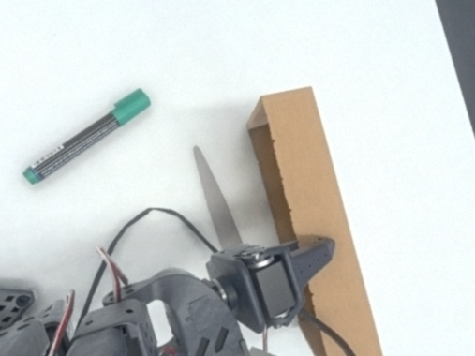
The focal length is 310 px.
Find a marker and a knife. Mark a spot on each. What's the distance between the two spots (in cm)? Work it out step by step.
Marker: at (52, 164), depth ≈ 27.0 cm
Knife: at (230, 237), depth ≈ 34.3 cm
Difference across the image ≈ 18.2 cm
Depth difference = 34.3 - 27.0 = 7.3 cm
Distance = √(difference across the image² + depth difference²) = √(18.2² + 7.3²) = 19.6 cm
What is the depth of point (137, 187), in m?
0.312
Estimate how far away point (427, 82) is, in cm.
50.7
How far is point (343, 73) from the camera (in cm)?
43.7
